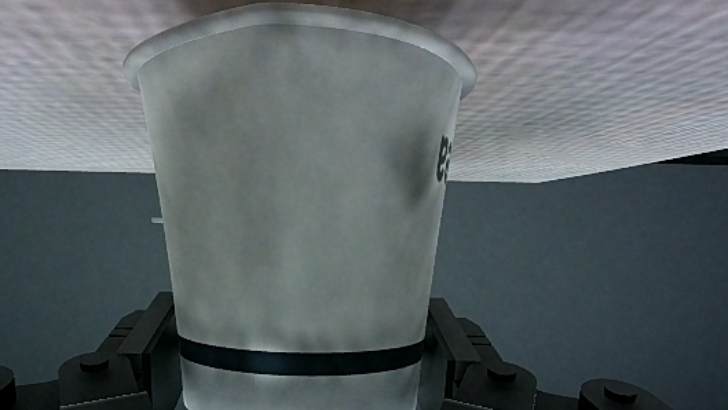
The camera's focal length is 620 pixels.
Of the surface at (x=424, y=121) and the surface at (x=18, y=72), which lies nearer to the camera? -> The surface at (x=424, y=121)
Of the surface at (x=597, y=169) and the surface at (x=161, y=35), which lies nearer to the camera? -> The surface at (x=161, y=35)
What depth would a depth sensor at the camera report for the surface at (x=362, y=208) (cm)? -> 11.1 cm
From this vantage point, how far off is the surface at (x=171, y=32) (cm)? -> 10.5 cm
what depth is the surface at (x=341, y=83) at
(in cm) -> 10.4 cm
